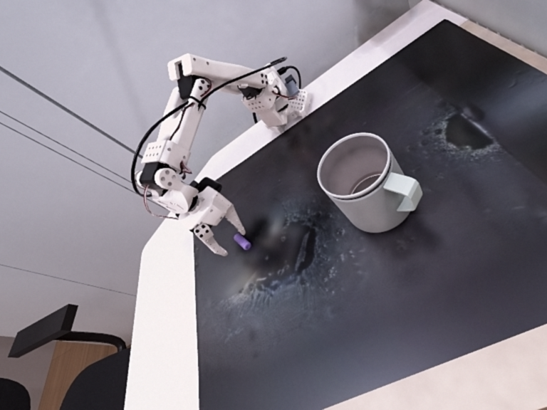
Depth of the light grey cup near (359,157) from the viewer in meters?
0.359 m from the camera.

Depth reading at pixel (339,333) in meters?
Pixel (339,333) sits about 0.330 m away.

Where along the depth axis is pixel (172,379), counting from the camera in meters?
The camera is 0.451 m from pixel (172,379).

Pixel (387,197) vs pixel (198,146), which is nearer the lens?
That would be pixel (387,197).

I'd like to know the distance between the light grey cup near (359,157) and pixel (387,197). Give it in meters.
0.080 m or so.

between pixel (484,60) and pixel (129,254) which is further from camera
It's pixel (129,254).

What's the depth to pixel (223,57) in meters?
The camera is 0.621 m from pixel (223,57).

